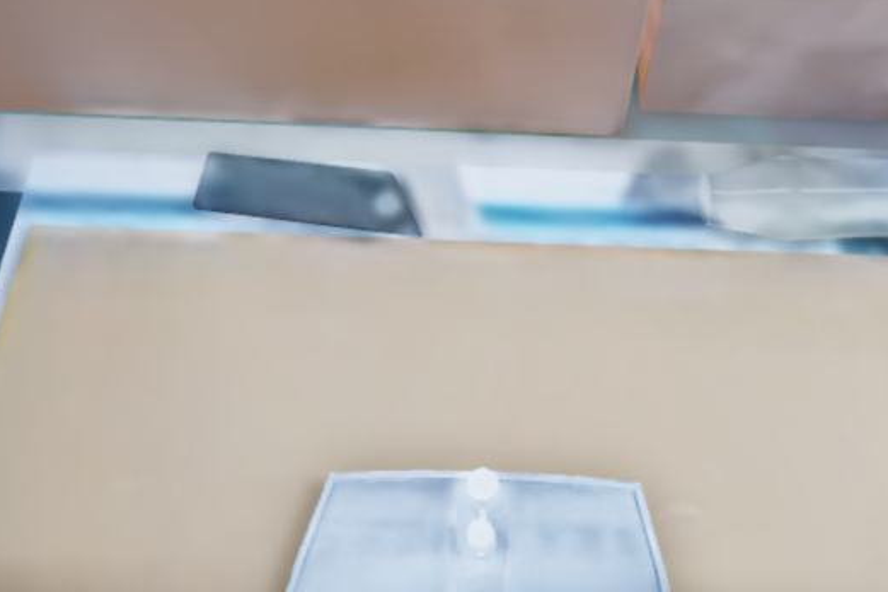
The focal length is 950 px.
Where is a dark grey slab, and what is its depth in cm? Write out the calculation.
Location: (372, 188)
Endpoints: (199, 178), (408, 204)
Size in the image = √((408 − 199)² + (204 − 178)²) = 211 px
True size ≈ 5.2 cm
Distance = focal length × true size ÷ size in the image = 950 × 5.2 ÷ 211 = 23.4 cm
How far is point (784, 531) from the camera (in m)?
0.20
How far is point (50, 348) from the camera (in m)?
0.21
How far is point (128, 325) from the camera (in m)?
0.21
